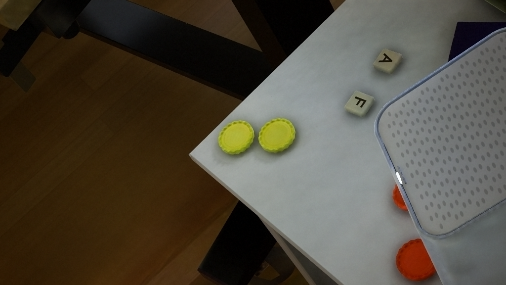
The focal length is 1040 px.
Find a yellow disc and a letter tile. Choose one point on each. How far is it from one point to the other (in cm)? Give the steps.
Yellow disc: pixel (232, 135), depth ≈ 89.9 cm
Letter tile: pixel (388, 58), depth ≈ 88.2 cm
Difference across the image ≈ 14.7 cm
Depth difference = 89.9 - 88.2 = 1.7 cm
Total distance = √(difference across the image² + depth difference²) = √(14.7² + 1.7²) = 14.8 cm
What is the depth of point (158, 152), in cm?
176.4
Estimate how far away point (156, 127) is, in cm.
179.7
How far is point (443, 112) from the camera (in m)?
0.596
